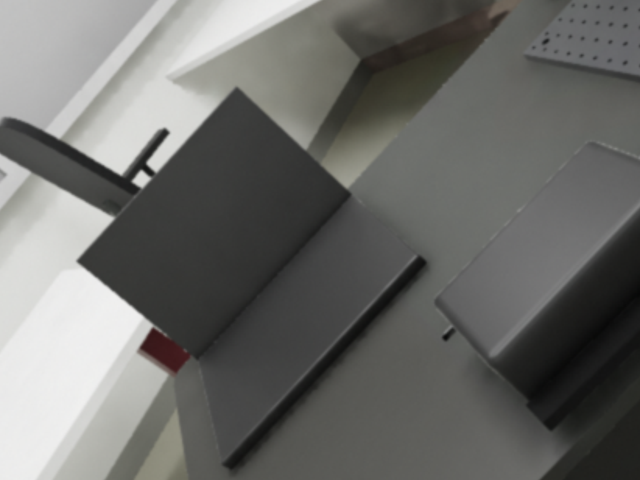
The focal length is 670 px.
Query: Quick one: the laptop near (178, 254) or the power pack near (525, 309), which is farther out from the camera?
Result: laptop
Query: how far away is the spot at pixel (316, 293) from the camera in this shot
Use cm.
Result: 87.8
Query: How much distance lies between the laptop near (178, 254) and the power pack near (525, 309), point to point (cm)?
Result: 59.7
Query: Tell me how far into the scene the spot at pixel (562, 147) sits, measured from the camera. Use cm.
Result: 73.3
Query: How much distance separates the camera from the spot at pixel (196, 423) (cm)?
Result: 93.3
